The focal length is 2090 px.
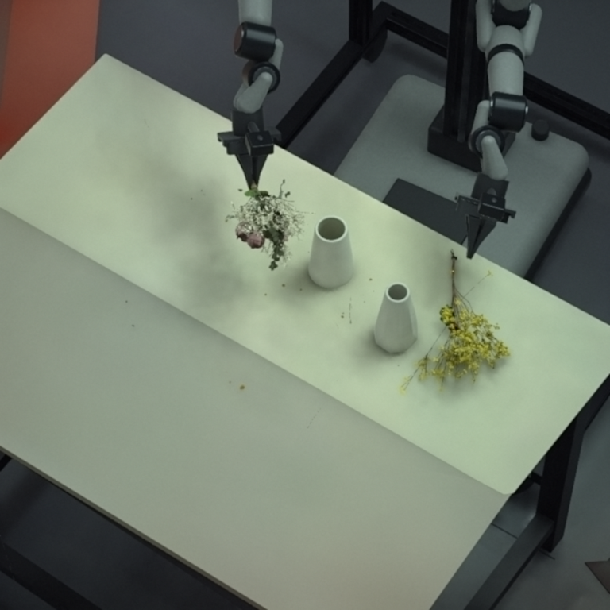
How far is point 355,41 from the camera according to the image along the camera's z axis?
4813 millimetres

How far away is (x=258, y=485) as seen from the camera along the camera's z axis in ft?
11.364

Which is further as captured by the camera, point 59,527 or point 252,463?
point 59,527

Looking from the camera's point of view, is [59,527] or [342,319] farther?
[59,527]

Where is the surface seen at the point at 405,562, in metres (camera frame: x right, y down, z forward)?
(0.163, 0.417, 3.385)

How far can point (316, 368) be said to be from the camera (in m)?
3.582

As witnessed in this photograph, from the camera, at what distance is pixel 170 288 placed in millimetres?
3674

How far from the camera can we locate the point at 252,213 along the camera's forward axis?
11.616 ft

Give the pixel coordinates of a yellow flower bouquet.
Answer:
(445, 316)

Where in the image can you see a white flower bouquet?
(243, 232)

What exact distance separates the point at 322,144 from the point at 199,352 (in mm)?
1314

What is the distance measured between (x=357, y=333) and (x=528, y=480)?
81.5 centimetres

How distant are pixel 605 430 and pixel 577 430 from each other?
58.1 cm

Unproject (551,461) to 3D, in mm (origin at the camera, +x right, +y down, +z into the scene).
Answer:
(467, 297, 3961)

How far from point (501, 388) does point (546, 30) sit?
166.1 cm

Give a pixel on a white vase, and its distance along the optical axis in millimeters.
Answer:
(403,331), 3551 millimeters

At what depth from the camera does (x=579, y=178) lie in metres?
4.547

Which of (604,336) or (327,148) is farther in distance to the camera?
(327,148)

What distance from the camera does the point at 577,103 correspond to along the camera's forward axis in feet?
15.450

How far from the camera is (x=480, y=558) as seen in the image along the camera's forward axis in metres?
4.250
